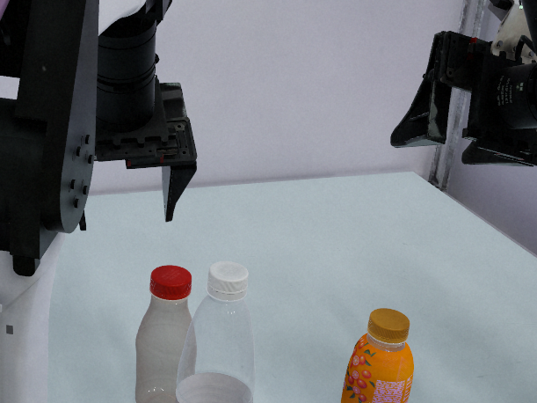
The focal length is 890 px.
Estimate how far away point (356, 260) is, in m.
1.23
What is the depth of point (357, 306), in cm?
111.9
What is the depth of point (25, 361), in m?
0.47
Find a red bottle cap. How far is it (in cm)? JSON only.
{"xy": [176, 276], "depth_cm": 84.9}
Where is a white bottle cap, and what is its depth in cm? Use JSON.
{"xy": [223, 288], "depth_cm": 69.6}
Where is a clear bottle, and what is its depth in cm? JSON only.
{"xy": [221, 324], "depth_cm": 70.2}
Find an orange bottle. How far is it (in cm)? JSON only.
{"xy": [385, 367], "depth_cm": 85.5}
